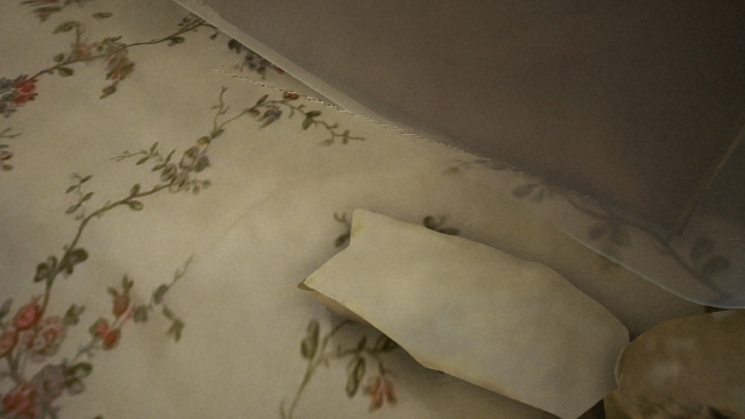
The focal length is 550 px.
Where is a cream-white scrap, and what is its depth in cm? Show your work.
Pixel: (413, 276)
Opposite edges: (330, 259), (615, 364)
Size in pixels = sqrt((615 - 330)**2 + (364 - 259)**2) = 304 px
Physical size ~ 7.9 cm
Depth = focal length * physical size / size in pixels = 550 * 7.9 / 304 = 14.3 cm
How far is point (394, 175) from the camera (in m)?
0.198
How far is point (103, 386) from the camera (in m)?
0.182
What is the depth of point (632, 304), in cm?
16.5
